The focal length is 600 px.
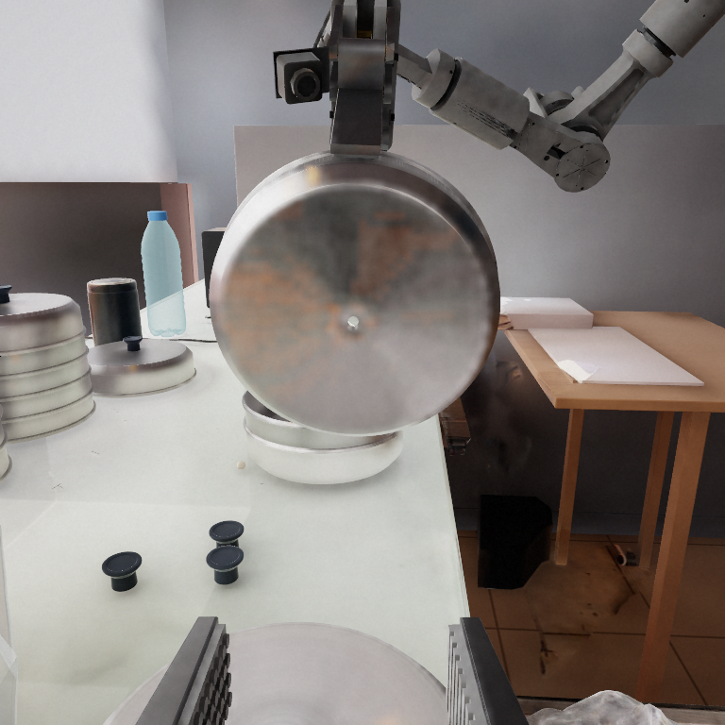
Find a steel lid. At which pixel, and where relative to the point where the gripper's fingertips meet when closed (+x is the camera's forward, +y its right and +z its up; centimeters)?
(348, 227), offset (13.7, -0.1, 13.5)

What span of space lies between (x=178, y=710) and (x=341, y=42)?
29.6cm

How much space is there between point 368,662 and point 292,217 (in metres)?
0.199

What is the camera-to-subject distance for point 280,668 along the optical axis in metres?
0.250

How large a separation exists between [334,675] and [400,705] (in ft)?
0.098

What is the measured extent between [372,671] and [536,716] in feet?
0.577

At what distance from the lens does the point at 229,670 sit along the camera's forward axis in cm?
24.9

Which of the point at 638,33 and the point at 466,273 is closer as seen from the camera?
the point at 466,273

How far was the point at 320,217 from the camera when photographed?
0.281 metres

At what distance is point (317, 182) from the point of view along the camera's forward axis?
0.904 ft

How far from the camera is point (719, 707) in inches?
15.32

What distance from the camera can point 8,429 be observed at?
0.607m

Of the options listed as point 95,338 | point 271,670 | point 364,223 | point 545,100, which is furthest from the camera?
point 95,338

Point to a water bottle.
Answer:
(160,261)

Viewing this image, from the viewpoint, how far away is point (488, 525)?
1.682 m

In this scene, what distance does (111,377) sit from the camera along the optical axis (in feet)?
2.409

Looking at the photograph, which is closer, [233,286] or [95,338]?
[233,286]

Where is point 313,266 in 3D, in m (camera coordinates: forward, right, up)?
(0.291, -0.023, 0.046)

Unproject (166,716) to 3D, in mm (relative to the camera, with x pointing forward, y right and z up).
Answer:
(113, -37, -66)
